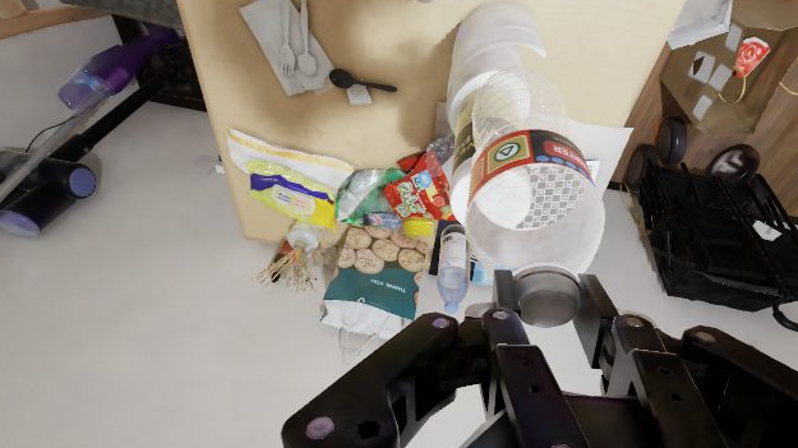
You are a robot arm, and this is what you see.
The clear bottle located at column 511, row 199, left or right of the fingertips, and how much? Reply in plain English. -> The left/right displacement of the clear bottle located at column 511, row 199 relative to the tool tip is 1.4 cm left.
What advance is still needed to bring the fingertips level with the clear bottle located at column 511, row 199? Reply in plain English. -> The forward offset of the clear bottle located at column 511, row 199 from the gripper's fingertips along the gripper's pointing direction is 1.6 cm.
